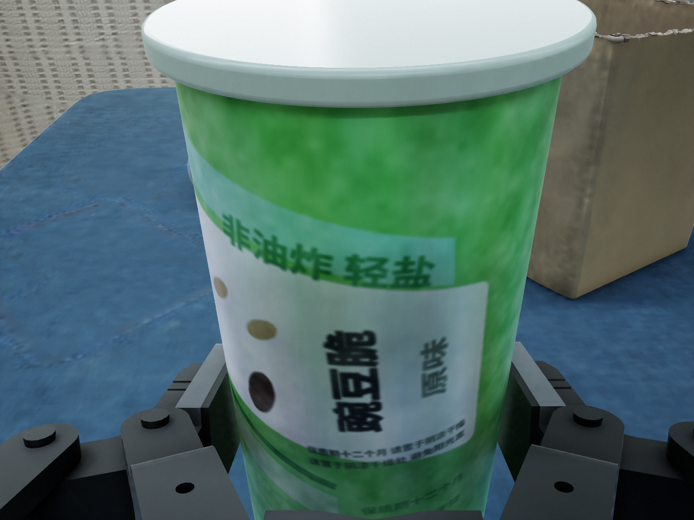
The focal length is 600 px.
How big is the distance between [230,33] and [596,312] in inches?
13.03

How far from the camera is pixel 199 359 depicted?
0.332 m

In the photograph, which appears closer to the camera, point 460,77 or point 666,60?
point 460,77

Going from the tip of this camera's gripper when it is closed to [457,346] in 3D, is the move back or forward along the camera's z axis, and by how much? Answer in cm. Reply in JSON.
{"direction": "back", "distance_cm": 5.2}

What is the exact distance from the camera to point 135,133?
654mm

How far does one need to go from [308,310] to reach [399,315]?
0.014 metres

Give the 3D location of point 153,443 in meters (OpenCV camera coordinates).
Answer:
(-0.033, 0.031, 0.101)

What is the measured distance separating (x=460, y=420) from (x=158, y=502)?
0.057m

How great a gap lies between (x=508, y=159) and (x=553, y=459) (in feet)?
0.142

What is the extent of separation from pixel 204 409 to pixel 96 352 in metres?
0.251

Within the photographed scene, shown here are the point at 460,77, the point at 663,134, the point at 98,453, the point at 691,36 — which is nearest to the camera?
the point at 460,77

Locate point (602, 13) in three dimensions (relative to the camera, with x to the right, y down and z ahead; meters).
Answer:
(0.184, -0.178, 0.431)

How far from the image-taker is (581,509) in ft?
0.245

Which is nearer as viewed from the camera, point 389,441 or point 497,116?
point 497,116

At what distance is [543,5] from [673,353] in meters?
0.291

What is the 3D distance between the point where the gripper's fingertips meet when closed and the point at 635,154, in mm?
258

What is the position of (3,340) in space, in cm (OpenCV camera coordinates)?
(-20.0, 4.7, 34.8)

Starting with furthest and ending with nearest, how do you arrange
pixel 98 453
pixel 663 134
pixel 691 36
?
pixel 663 134 → pixel 691 36 → pixel 98 453

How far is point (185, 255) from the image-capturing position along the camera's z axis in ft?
1.405

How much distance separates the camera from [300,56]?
0.073 meters

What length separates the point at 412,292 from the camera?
0.090 meters

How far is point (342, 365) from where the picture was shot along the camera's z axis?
0.098 meters

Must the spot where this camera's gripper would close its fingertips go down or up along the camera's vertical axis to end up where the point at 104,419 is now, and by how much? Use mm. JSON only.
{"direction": "down", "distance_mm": 48}

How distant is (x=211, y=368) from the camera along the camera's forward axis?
0.134m

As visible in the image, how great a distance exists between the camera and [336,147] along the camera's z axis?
0.077 metres

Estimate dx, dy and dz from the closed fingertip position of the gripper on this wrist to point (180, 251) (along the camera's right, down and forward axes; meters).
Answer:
(-0.126, -0.037, 0.283)
